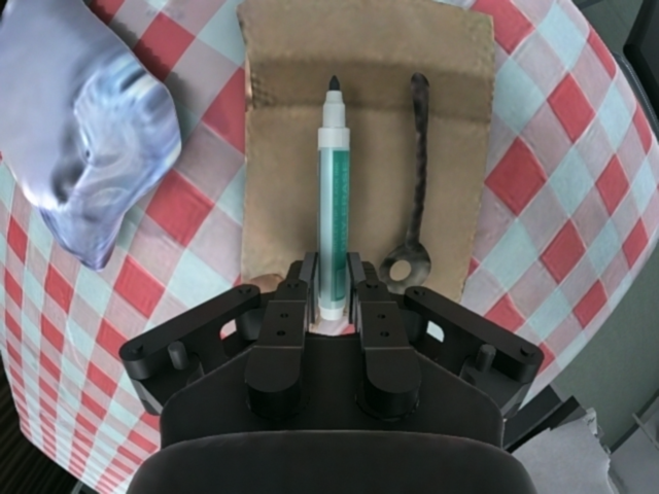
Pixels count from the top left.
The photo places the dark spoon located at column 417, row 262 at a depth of 181 millimeters.
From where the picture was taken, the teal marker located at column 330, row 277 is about 152 millimeters away.
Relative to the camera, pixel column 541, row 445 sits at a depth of 237 millimeters.
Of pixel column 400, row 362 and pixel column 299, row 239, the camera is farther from pixel column 299, row 239.
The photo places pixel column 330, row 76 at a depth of 143 millimeters.
